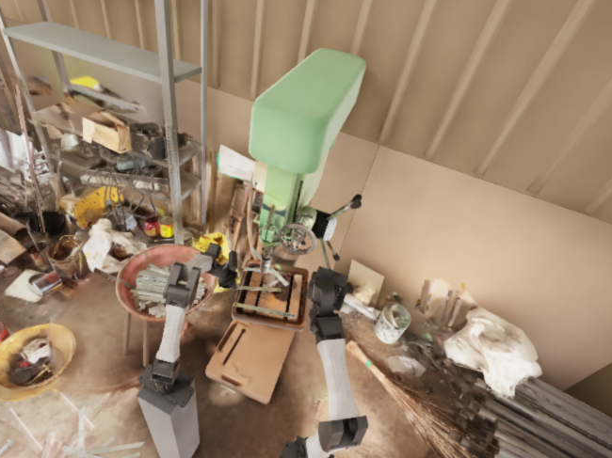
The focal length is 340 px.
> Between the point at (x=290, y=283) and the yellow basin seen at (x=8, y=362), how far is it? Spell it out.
One hundred sixty-three centimetres.
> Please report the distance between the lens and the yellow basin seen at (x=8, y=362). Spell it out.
One hundred seventy-nine centimetres.
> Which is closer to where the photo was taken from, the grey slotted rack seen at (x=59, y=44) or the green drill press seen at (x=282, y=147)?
The green drill press.
